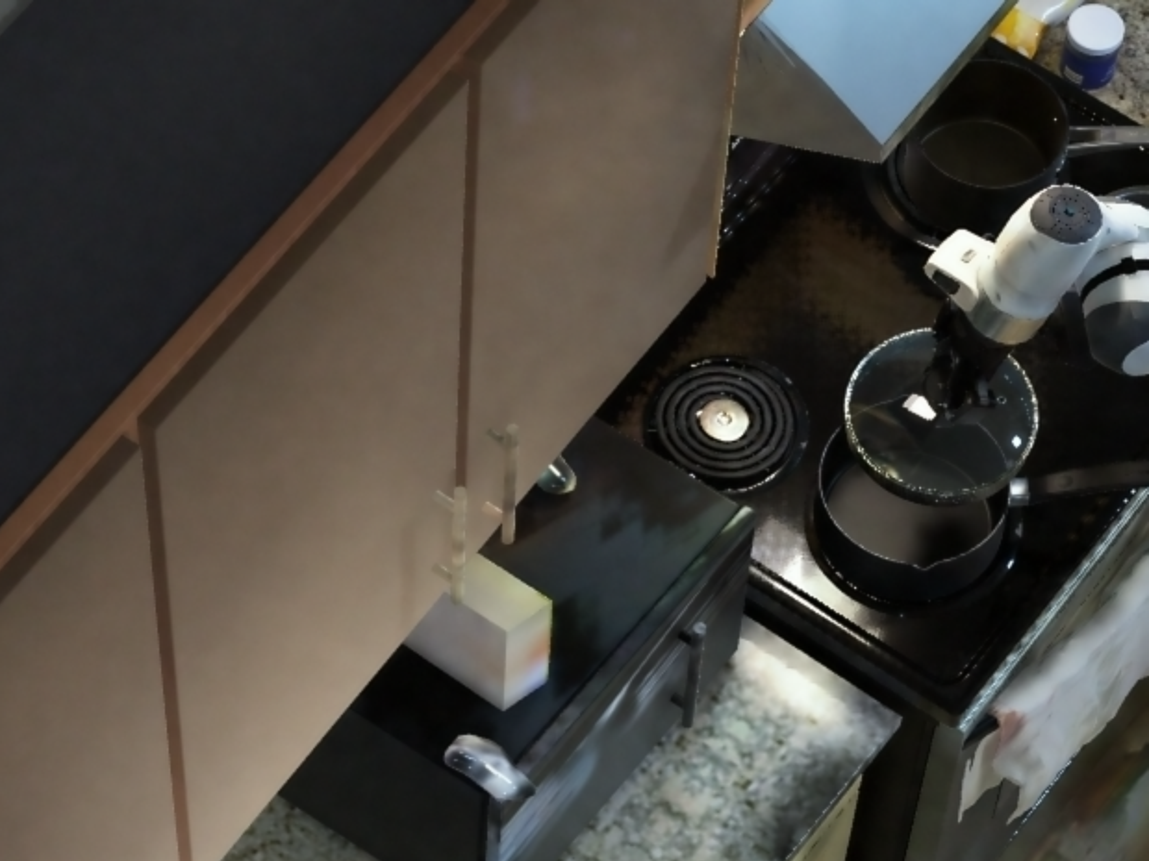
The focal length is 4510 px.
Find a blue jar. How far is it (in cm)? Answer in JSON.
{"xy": [1077, 74], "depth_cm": 521.4}
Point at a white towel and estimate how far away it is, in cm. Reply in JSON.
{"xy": [1053, 724], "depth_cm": 492.8}
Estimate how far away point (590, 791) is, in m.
4.684
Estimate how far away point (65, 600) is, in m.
3.414
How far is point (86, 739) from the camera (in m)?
3.621
